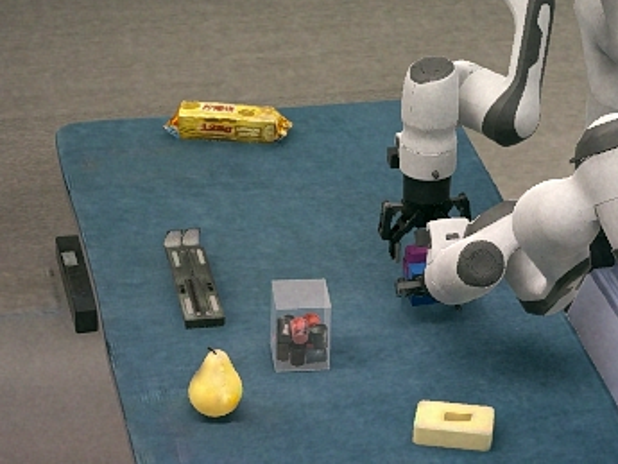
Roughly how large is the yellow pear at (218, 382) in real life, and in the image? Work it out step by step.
Physical size ≈ 8.3 cm
Edges: (203, 413), (229, 361)
Size in pixels = sqrt((229 - 203)^2 + (413 - 361)^2) = 58 px
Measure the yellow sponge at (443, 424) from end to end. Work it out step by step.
Physical size ≈ 11.4 cm
Edges: (413, 421), (492, 429)
Size in pixels = sqrt((492 - 413)^2 + (429 - 421)^2) = 79 px
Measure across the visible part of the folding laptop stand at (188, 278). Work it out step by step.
Physical size ≈ 6.3 cm
Edges: (173, 283), (211, 273)
Size in pixels = sqrt((211 - 173)^2 + (283 - 273)^2) = 39 px
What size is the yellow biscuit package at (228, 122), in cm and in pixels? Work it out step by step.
Physical size ≈ 21.6 cm
Edges: (170, 119), (291, 126)
Size in pixels = sqrt((291 - 170)^2 + (126 - 119)^2) = 121 px
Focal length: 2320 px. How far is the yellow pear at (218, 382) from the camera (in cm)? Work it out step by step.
Distance = focal length * physical size / size in pixels = 2320 * 8.3 / 58 = 332.0 cm
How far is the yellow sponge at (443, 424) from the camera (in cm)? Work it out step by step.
Distance = focal length * physical size / size in pixels = 2320 * 11.4 / 79 = 334.8 cm
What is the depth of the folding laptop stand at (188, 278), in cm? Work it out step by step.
Distance = focal length * physical size / size in pixels = 2320 * 6.3 / 39 = 374.8 cm
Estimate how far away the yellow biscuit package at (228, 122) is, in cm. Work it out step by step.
Distance = focal length * physical size / size in pixels = 2320 * 21.6 / 121 = 414.1 cm
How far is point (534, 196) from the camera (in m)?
3.160
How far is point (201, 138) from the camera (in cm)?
414.1
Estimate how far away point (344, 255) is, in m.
3.811
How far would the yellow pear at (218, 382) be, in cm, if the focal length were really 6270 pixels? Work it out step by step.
Distance = focal length * physical size / size in pixels = 6270 * 8.3 / 58 = 897.3 cm
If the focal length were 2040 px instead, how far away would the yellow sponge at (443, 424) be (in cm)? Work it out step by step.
Distance = focal length * physical size / size in pixels = 2040 * 11.4 / 79 = 294.4 cm
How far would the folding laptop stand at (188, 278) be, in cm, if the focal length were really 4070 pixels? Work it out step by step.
Distance = focal length * physical size / size in pixels = 4070 * 6.3 / 39 = 657.5 cm
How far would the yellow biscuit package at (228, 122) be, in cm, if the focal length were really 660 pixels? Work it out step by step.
Distance = focal length * physical size / size in pixels = 660 * 21.6 / 121 = 117.8 cm
